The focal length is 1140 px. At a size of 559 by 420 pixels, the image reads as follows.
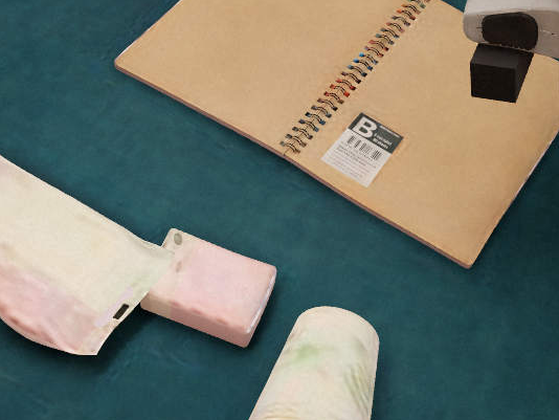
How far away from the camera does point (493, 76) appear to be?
621 mm

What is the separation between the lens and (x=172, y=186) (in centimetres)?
77.5

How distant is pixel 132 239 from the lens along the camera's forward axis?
71.7 cm

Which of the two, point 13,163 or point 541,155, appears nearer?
point 13,163

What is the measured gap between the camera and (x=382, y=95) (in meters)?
0.836

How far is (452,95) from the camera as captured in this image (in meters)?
0.845

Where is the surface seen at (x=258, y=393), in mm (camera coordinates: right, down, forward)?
(-13, 111, 688)

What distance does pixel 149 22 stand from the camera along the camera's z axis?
86.6 centimetres

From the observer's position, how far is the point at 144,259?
2.333 feet

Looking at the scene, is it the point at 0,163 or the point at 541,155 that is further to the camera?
the point at 541,155

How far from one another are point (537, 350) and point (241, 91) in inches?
10.96

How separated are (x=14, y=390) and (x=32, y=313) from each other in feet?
0.153

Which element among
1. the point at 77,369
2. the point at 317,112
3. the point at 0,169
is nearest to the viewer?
the point at 77,369

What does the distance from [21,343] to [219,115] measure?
0.728 feet

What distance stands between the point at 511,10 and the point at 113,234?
0.281 metres

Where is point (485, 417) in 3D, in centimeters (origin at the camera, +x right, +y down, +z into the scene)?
(12.5, 12.6, 69.5)

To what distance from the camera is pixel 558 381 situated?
71.5 centimetres
